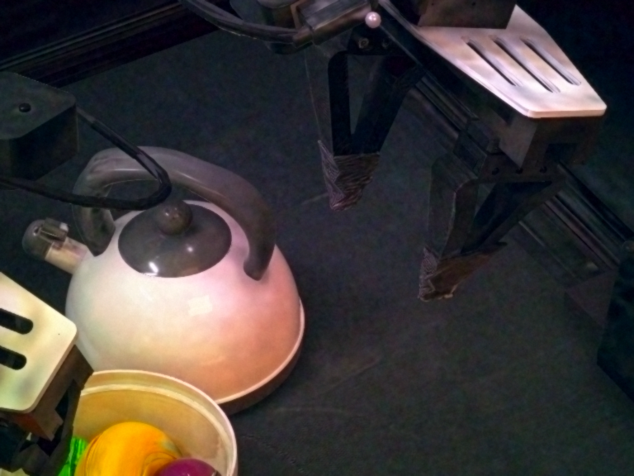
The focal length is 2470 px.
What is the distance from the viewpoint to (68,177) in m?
1.399

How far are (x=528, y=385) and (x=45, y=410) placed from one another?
356 millimetres

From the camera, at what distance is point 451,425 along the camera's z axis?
4.070ft

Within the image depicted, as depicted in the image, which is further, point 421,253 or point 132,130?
point 132,130

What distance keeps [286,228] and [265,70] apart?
0.474 feet

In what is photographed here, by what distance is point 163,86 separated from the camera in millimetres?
1459

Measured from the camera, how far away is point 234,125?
142.9 centimetres

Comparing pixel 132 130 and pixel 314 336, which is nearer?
pixel 314 336

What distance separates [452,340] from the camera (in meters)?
1.287

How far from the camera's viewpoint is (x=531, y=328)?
1.292m

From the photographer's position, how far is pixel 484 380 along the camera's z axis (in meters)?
1.264

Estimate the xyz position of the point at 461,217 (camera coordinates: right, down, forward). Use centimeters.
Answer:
(5.7, -0.8, 96.7)

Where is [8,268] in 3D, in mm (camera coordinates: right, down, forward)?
(-167, 16, 1342)

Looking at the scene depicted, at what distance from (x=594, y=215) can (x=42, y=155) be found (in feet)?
1.379

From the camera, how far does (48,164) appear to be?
39.92 inches

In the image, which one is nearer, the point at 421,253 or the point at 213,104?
the point at 421,253

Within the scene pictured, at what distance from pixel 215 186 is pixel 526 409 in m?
0.195
